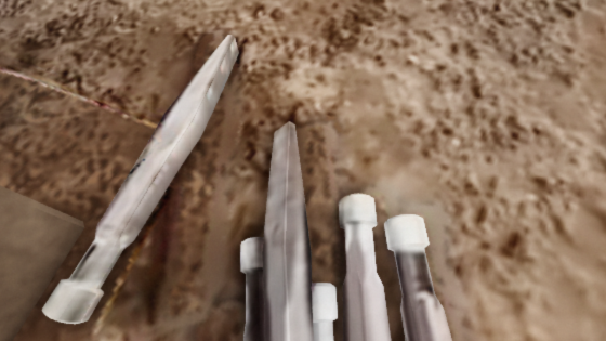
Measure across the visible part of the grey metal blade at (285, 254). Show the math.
True size ≈ 2.5 cm
Edges: (262, 255), (311, 254)
Size in pixels = √((311 - 262)² + (255 - 254)²) = 49 px
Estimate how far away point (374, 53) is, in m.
0.205
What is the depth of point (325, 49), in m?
0.209
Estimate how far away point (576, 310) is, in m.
0.140
